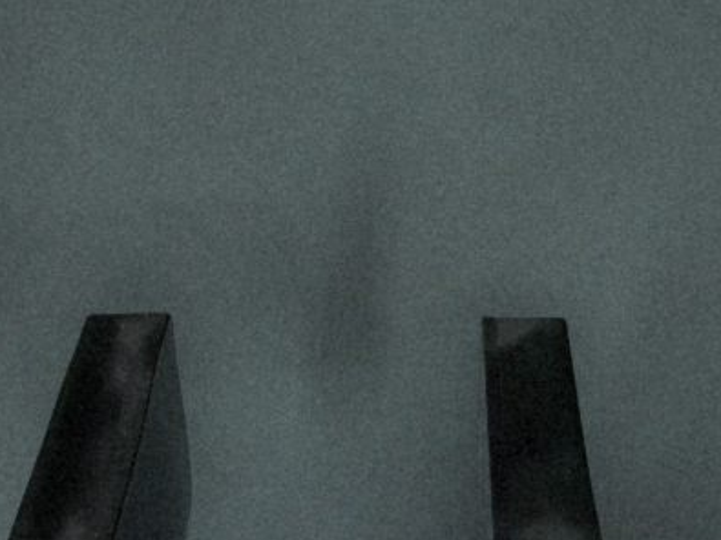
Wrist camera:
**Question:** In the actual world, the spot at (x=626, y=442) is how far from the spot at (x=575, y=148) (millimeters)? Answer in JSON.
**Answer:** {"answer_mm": 35}

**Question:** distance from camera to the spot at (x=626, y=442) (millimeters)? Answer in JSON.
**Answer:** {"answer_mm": 140}

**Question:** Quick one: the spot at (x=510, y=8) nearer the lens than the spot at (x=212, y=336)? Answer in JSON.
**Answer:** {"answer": true}

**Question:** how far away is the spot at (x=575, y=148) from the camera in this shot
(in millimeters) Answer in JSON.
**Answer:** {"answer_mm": 123}

